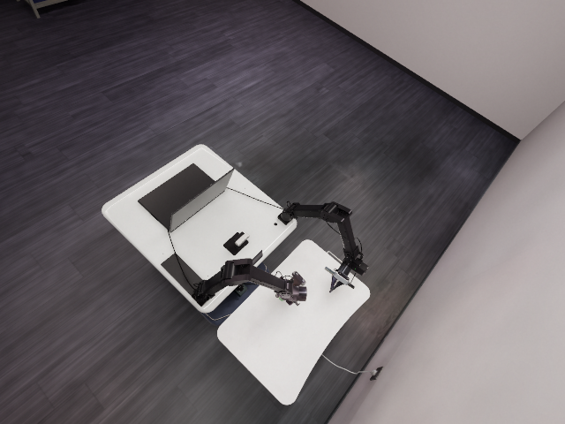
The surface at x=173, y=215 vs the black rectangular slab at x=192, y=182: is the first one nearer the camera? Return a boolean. true
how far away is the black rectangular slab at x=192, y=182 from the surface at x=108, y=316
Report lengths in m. 1.07 metres
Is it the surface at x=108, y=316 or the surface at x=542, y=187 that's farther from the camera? the surface at x=108, y=316
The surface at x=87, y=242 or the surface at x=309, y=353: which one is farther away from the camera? the surface at x=87, y=242
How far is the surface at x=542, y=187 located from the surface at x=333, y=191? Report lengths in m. 1.49 metres
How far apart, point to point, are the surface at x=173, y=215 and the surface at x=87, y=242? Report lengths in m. 1.27 metres
